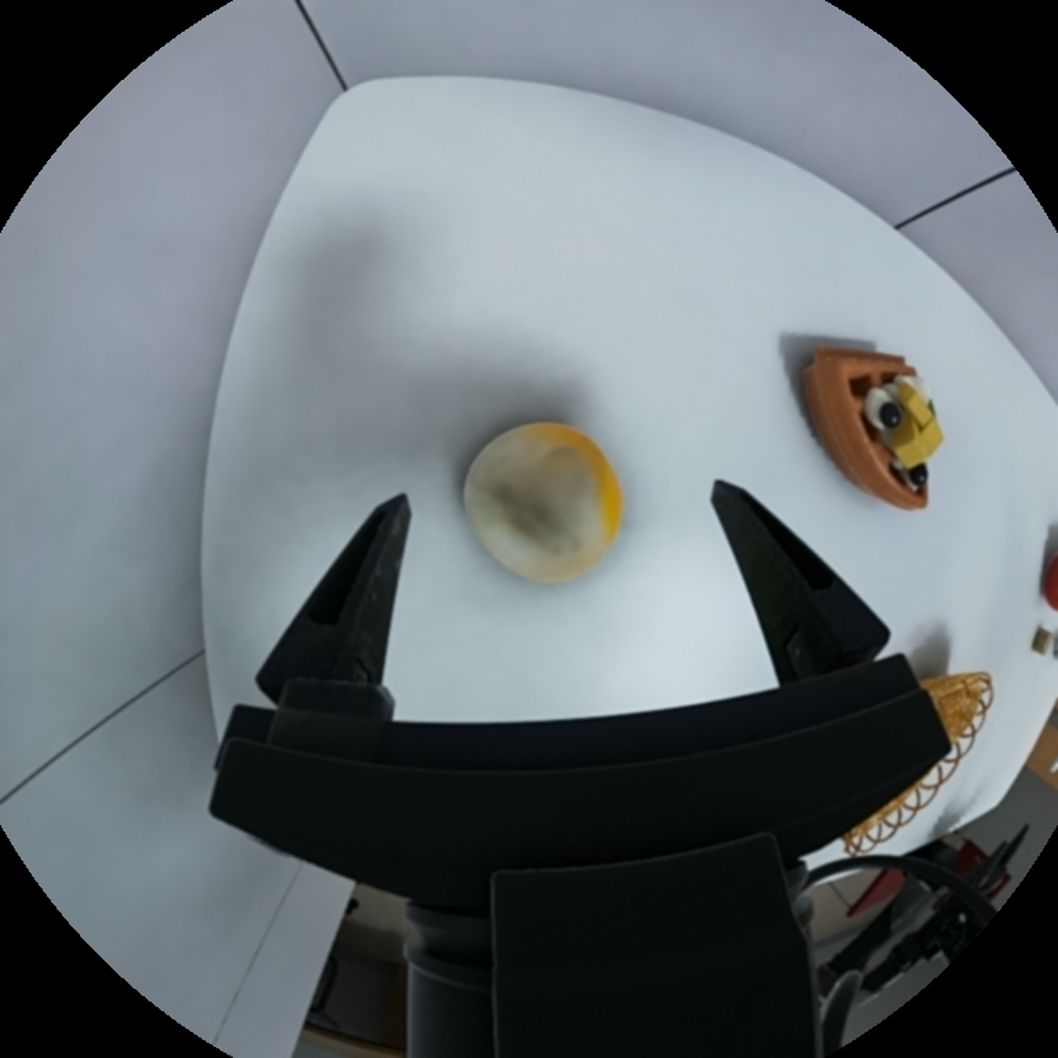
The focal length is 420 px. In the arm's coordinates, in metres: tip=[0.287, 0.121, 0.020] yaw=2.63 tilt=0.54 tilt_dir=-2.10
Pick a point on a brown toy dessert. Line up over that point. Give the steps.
Brown toy dessert: at (850, 413)
Where the gripper would land: (556, 487)
Error right in the picture ≈ 0.145 m
Error up in the picture ≈ 0.032 m
Picture right, in the arm's axes = (cos(yaw), sin(yaw)) = (cos(2.63), sin(2.63)) = (-0.872, 0.490)
Picture up, in the arm's axes = (-sin(yaw), cos(yaw)) = (-0.490, -0.872)
Move = error right × picture right + error up × picture up = 0.145 × (-0.872, 0.490) + 0.032 × (-0.490, -0.872) = (-0.142, 0.043) m
Target = tip + move = (0.287, 0.121) + (-0.142, 0.043) = (0.145, 0.164) m
Distance to move = √((-0.142)² + 0.043²) = 0.148 m
Lined up before moving (within 0.02 m)? 0.148 ≥ 0.02, so no
